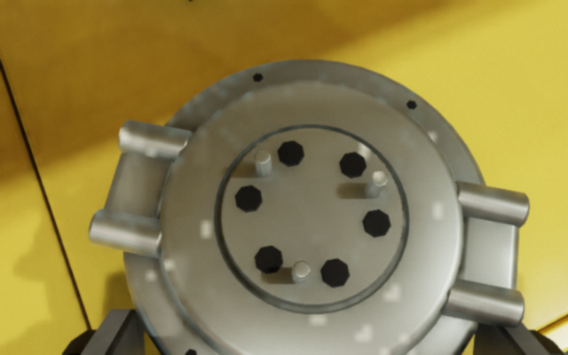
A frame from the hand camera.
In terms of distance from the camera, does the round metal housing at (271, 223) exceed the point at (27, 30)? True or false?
False
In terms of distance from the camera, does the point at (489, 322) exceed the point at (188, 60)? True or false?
False
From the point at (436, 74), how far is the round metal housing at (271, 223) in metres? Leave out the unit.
0.135
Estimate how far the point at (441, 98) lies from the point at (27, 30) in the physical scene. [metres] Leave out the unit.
0.181
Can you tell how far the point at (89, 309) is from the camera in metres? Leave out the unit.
0.185
